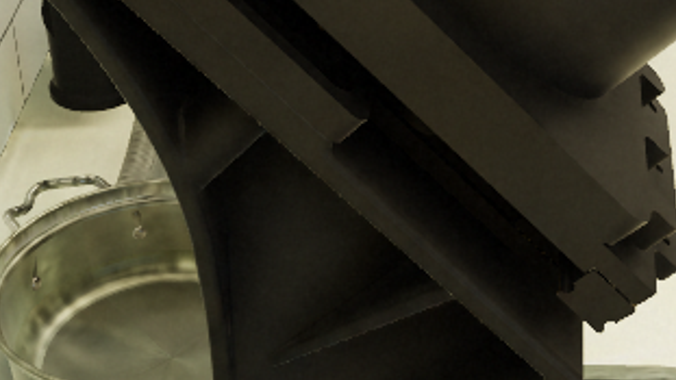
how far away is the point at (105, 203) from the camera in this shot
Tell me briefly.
Maybe 37.0 centimetres.
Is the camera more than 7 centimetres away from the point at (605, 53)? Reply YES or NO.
YES
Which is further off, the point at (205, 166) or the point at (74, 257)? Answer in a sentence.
That would be the point at (74, 257).
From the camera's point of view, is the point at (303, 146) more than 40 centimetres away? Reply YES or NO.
NO
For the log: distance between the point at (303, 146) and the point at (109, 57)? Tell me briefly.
About 2.8 centimetres, straight-line.
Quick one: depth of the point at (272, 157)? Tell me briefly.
Approximately 18.6 centimetres.
